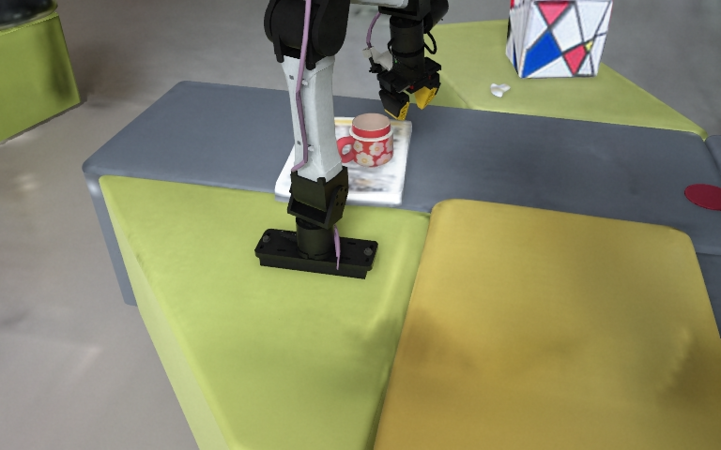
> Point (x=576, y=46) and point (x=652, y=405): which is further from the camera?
Point (x=576, y=46)
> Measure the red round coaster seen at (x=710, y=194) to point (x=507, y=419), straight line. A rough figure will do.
74 centimeters
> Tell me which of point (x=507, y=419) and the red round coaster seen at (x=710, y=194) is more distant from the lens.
The red round coaster seen at (x=710, y=194)
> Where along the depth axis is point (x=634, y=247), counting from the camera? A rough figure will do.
98 centimeters
